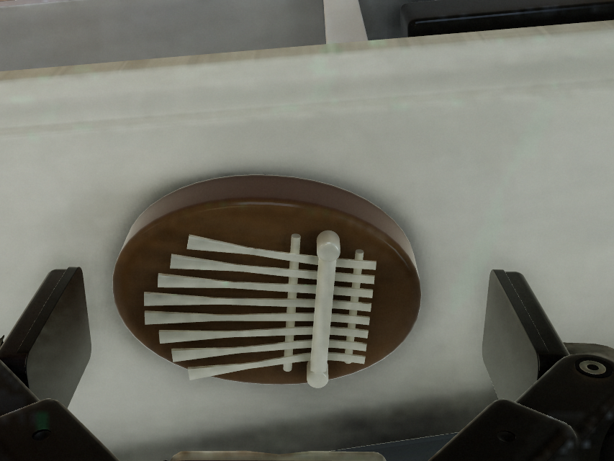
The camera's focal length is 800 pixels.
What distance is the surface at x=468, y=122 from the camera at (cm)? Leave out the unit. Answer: 18.0
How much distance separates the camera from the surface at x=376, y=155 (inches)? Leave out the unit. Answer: 7.2
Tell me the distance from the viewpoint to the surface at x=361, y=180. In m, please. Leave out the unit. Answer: 0.186
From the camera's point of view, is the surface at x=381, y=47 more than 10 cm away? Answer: yes
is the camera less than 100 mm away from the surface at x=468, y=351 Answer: no
